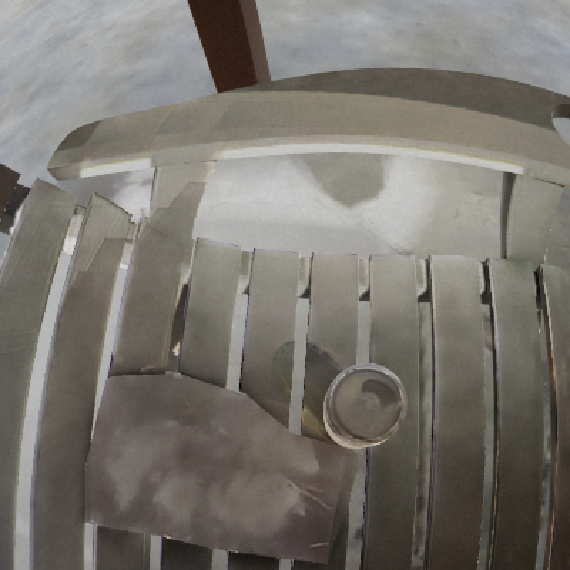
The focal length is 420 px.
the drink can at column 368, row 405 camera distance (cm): 26.6
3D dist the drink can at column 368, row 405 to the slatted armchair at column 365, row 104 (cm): 21.2
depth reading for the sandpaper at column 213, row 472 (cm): 32.2
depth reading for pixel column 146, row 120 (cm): 30.3
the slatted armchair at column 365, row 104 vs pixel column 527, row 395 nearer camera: slatted armchair at column 365, row 104
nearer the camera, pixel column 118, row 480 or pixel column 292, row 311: pixel column 118, row 480
